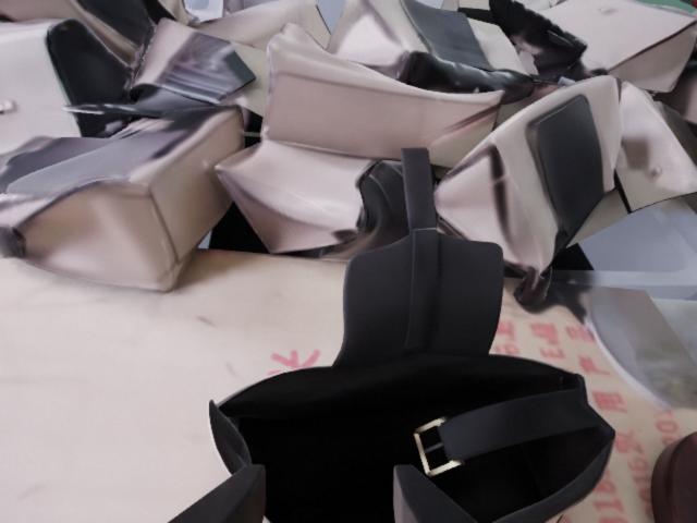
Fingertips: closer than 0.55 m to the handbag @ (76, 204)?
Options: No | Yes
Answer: Yes
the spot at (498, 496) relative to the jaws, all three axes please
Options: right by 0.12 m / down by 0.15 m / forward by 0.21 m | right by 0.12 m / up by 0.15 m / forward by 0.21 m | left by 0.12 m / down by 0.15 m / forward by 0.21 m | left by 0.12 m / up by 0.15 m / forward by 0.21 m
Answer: right by 0.12 m / down by 0.15 m / forward by 0.21 m
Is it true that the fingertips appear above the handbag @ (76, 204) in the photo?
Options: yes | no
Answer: no
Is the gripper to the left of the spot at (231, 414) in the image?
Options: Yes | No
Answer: No
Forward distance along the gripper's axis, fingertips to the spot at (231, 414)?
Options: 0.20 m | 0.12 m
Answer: 0.20 m
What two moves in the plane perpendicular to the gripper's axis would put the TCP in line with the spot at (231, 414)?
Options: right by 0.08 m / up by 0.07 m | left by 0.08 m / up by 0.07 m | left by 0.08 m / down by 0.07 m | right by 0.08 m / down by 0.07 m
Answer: left by 0.08 m / down by 0.07 m
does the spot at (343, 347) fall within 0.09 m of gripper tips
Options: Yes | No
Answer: No
